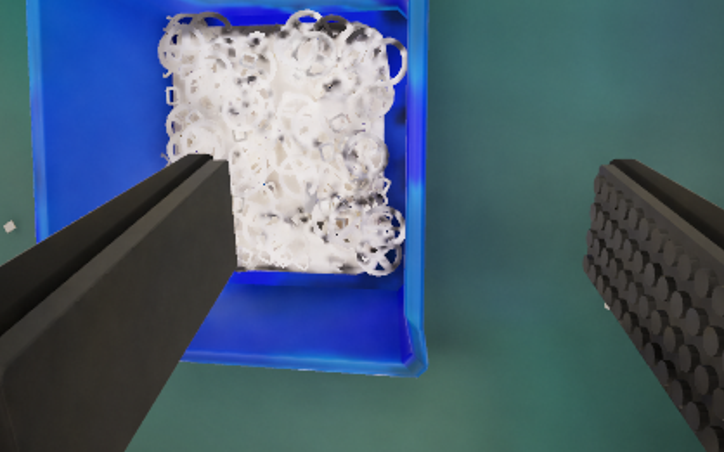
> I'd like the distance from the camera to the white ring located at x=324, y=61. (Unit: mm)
208mm
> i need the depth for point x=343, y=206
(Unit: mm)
210mm
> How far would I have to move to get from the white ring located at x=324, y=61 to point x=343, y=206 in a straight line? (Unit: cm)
5.1cm
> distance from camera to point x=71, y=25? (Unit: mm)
184mm
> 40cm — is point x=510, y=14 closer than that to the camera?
Yes
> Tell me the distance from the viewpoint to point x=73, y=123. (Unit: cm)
18.6cm
